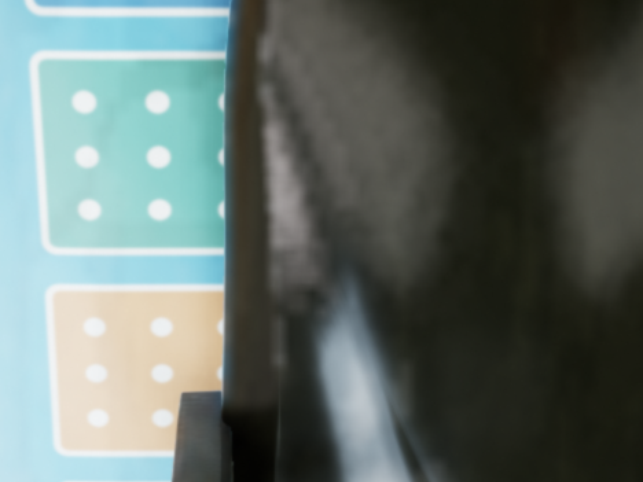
[INFO] point (80, 298) or point (614, 105) farther away: point (80, 298)
[INFO] depth at point (73, 164) (centimetres): 16
[INFO] depth at point (636, 247) (centimetres): 13
[INFO] point (426, 242) distance to camera (centimetres): 13
[INFO] true distance point (268, 415) to point (73, 164) (centimetres): 5
